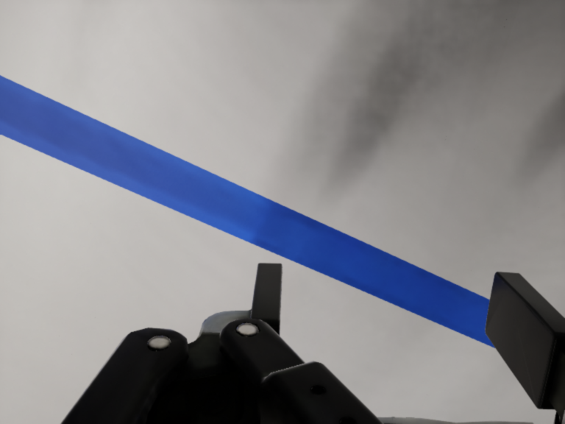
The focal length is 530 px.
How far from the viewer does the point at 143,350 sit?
0.356ft

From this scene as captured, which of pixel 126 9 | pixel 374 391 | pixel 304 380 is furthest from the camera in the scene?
pixel 374 391

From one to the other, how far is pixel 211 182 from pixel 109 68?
0.194 feet

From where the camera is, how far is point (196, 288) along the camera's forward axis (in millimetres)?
251

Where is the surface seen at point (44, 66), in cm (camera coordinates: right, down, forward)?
(-8.9, -5.4, 19.9)

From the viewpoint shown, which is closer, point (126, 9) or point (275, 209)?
point (126, 9)

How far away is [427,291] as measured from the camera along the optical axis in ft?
0.827

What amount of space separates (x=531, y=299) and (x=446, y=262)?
0.103 meters

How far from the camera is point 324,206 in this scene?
0.752 ft

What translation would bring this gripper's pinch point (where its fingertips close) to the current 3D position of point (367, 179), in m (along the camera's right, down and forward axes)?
(0.004, -0.038, 0.053)

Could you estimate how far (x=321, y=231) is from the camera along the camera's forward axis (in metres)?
0.235

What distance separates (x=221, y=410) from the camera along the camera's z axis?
0.377ft

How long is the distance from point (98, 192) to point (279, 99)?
8.7cm

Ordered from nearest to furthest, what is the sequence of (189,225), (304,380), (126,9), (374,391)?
(304,380) → (126,9) → (189,225) → (374,391)

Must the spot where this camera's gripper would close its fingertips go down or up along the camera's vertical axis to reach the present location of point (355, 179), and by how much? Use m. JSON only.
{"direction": "up", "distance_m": 0.038}

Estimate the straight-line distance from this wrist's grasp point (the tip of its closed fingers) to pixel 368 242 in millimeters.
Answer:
69

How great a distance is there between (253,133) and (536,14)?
0.112 m

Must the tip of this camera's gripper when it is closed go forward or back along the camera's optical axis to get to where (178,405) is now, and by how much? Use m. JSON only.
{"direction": "back", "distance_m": 0.059}

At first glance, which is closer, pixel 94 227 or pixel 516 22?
pixel 516 22

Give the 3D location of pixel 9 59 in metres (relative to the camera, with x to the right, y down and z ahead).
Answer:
(-0.102, -0.057, 0.198)

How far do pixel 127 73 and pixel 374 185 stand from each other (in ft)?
0.355

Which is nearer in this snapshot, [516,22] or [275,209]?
[516,22]

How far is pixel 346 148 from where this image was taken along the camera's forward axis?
0.216 m

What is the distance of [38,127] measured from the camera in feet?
0.691

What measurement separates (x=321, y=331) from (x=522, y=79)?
0.478 ft

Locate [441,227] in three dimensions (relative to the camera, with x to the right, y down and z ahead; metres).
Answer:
(0.070, 0.007, 0.234)

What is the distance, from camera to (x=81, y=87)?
7.99 inches
